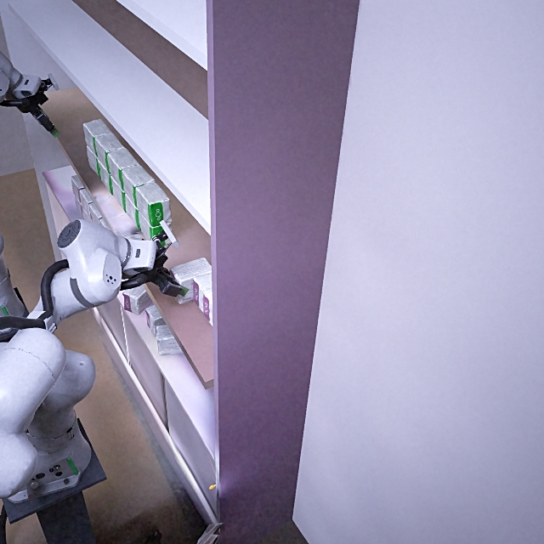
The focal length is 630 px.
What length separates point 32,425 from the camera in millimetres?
1435

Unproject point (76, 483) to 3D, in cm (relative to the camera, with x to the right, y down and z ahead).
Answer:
(-48.1, 51.8, 154.4)

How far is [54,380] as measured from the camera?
3.667 feet

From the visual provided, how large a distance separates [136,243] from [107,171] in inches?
22.97

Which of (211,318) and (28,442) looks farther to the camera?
(211,318)

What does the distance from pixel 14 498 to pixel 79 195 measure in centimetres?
116.3

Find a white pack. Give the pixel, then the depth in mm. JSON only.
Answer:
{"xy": [107, 141], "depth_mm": 1876}

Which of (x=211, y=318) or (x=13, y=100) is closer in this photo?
(x=211, y=318)

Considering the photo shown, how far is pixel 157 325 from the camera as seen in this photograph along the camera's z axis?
191.5cm

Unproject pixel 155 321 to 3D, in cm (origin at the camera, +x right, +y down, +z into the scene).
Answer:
(-35.3, 15.0, 190.1)

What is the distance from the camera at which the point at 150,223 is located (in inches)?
66.30

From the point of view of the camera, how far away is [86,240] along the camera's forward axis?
4.214 ft

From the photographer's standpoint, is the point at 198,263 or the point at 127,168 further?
the point at 127,168

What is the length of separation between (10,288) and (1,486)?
0.997 metres

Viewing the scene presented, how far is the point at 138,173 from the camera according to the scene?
1744mm

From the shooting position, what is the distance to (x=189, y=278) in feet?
5.016

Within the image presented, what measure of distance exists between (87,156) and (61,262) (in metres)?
0.781

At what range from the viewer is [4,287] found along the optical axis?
74.30 inches
